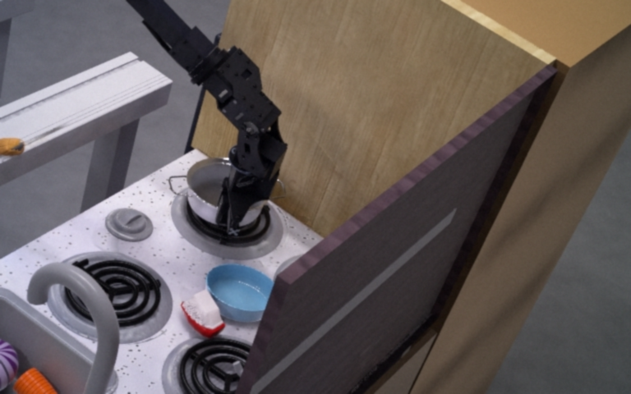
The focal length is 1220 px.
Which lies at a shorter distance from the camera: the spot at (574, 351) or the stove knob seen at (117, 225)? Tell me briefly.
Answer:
The stove knob seen at (117, 225).
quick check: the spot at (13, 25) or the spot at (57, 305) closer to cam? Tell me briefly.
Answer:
The spot at (57, 305) is in front.
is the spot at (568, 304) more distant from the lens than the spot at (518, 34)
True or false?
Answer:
True
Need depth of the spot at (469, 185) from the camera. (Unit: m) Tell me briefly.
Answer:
Maybe 1.23 m.
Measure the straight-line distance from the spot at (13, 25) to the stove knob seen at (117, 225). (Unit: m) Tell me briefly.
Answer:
~1.34 m
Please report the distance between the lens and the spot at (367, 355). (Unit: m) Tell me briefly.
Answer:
Its depth is about 1.28 m.
